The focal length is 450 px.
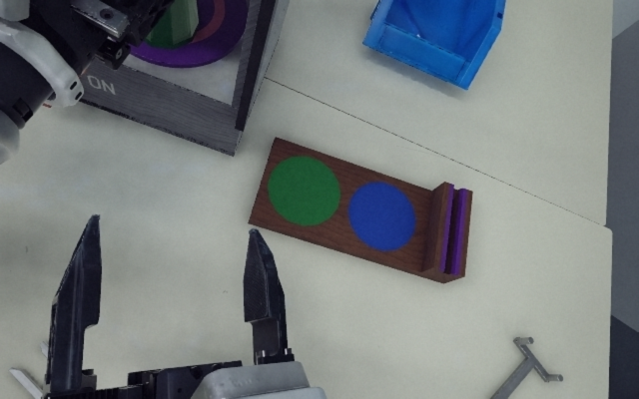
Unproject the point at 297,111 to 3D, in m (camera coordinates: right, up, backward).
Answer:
(-0.022, 0.087, -0.444)

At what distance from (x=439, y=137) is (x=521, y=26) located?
227 mm

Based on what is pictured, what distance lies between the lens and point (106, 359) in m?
0.327

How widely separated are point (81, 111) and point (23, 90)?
0.206 meters

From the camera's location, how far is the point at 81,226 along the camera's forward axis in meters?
0.353

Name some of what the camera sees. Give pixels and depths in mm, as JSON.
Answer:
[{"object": "brown wooden stand", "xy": [305, 201], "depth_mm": 399}, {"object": "fork", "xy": [22, 376], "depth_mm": 306}]

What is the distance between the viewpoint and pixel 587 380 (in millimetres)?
429

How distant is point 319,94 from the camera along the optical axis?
45.8 cm

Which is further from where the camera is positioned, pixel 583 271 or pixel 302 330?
pixel 583 271

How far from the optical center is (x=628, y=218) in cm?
104.1

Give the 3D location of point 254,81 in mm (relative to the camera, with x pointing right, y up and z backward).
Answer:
(-41, 74, -284)

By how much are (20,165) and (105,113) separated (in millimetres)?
77

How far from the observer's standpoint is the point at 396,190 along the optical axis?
0.429 m

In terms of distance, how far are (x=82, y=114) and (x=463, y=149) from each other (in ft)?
1.218

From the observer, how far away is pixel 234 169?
0.405 meters

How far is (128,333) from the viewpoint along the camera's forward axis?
0.337 meters

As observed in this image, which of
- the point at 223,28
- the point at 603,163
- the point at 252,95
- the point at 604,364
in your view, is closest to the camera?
the point at 252,95

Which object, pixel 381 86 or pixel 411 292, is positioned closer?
pixel 411 292
